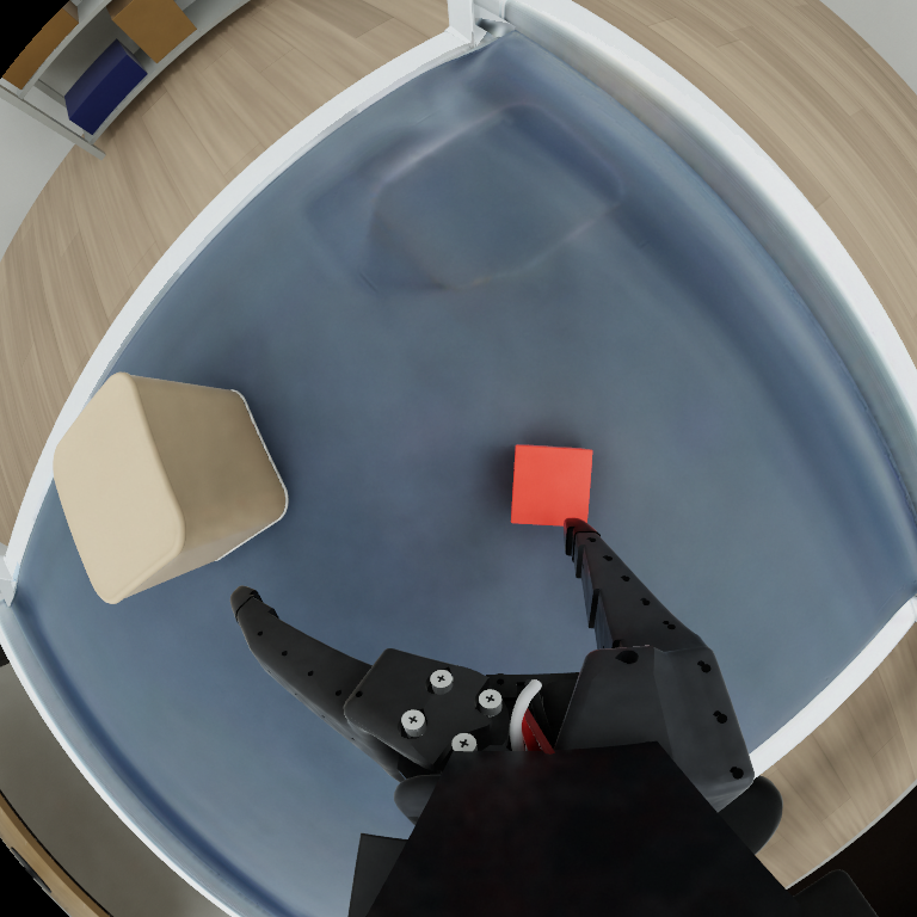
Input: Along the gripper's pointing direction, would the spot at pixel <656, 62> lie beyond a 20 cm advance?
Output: nope
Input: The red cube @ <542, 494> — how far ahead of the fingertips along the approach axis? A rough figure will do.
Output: 2 cm
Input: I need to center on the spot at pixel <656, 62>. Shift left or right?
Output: right
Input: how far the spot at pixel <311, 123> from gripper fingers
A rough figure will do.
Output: 26 cm
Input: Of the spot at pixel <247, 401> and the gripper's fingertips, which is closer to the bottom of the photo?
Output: the gripper's fingertips
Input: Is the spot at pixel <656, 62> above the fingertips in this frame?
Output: yep
